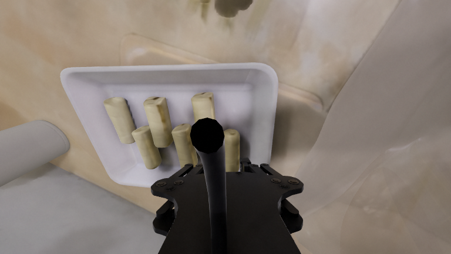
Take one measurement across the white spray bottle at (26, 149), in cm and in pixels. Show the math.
Physical size ≈ 6.7 cm
Endpoints: (15, 126), (36, 168)
Size in pixels = √((36 − 15)² + (168 − 126)²) = 47 px
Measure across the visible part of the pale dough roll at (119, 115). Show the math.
Physical size ≈ 6.5 cm
Endpoints: (112, 97), (131, 143)
Size in pixels = √((131 − 112)² + (143 − 97)²) = 50 px
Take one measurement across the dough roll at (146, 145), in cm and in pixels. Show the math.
Physical size ≈ 6.4 cm
Endpoints: (139, 127), (156, 167)
Size in pixels = √((156 − 139)² + (167 − 127)²) = 43 px
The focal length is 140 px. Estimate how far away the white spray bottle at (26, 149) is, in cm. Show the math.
Distance = focal length × physical size / size in pixels = 140 × 6.7 / 47 = 20.0 cm
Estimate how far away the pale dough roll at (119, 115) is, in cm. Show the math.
Distance = focal length × physical size / size in pixels = 140 × 6.5 / 50 = 18.2 cm
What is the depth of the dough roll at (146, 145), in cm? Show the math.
Distance = focal length × physical size / size in pixels = 140 × 6.4 / 43 = 20.8 cm
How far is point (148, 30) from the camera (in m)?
0.157
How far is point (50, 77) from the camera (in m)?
0.202
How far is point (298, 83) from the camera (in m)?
0.159
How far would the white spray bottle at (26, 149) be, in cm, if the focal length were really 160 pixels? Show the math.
Distance = focal length × physical size / size in pixels = 160 × 6.7 / 47 = 22.8 cm
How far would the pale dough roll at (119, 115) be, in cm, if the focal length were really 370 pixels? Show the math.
Distance = focal length × physical size / size in pixels = 370 × 6.5 / 50 = 48.1 cm
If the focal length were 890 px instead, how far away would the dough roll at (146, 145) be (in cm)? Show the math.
Distance = focal length × physical size / size in pixels = 890 × 6.4 / 43 = 132.5 cm
